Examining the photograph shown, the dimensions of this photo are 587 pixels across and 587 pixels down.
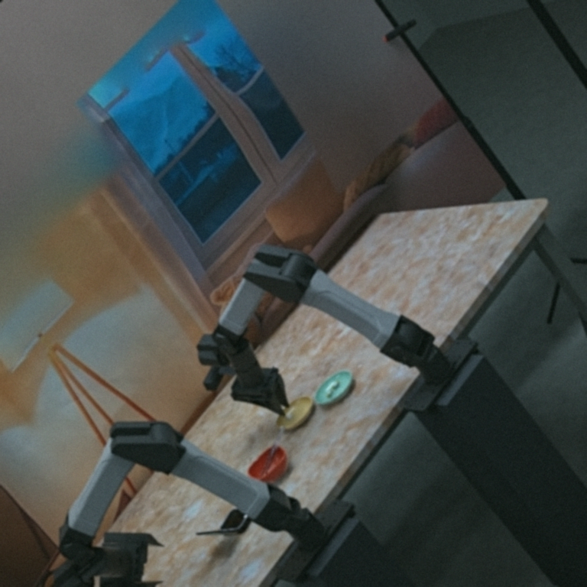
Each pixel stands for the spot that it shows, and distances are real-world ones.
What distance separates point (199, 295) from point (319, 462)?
66.5 cm

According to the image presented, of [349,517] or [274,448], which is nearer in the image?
[349,517]

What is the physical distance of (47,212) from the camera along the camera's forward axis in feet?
11.77

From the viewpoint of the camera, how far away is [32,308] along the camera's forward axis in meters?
3.61

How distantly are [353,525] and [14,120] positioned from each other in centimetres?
117.1

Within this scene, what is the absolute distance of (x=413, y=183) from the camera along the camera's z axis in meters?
4.22

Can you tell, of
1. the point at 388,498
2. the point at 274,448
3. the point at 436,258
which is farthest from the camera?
the point at 388,498

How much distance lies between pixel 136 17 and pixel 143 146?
0.29 metres

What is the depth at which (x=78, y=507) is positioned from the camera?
302.6 centimetres

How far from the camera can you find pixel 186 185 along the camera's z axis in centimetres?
377.5

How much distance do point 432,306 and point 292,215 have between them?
55.3 centimetres

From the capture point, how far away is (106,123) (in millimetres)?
3632

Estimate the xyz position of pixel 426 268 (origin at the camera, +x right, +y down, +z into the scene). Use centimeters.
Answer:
(31.2, -5.8, 375.6)

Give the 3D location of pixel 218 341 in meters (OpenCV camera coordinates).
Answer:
(-0.160, 0.102, 3.442)

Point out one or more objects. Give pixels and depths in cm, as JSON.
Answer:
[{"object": "pill box", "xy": [237, 527], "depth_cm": 338.3}, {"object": "green round dish", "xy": [341, 390], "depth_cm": 355.4}]

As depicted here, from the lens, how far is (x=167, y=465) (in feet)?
9.79

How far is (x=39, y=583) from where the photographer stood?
12.091 ft

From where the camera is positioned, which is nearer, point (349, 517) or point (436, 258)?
point (349, 517)
